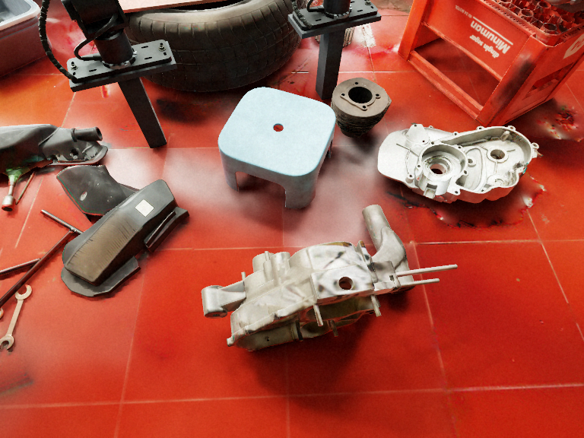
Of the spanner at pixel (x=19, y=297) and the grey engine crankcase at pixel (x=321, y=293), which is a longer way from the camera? spanner
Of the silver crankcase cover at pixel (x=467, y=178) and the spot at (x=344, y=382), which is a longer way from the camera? silver crankcase cover at pixel (x=467, y=178)
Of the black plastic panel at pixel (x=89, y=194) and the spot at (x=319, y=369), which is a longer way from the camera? black plastic panel at pixel (x=89, y=194)
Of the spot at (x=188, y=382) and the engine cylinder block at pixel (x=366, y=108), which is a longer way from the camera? engine cylinder block at pixel (x=366, y=108)
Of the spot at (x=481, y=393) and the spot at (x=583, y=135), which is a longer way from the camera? spot at (x=583, y=135)
